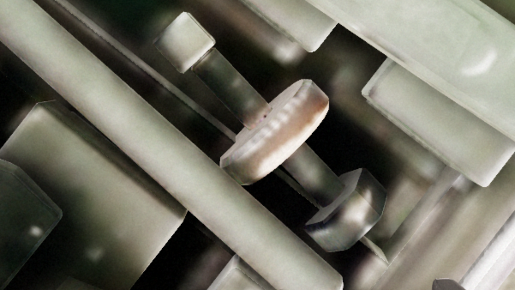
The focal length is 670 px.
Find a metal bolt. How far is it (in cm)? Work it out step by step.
Pixel: (337, 197)
Opposite edges: (168, 25), (371, 228)
Apparent size = √((371 - 168)² + (228 - 25)²) = 287 px
Real size ≈ 7.2 cm
Depth = focal length × real size / apparent size = 670 × 7.2 / 287 = 16.8 cm
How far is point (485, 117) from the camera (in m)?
0.153
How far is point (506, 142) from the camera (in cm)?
16.0
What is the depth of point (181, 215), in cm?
16.2
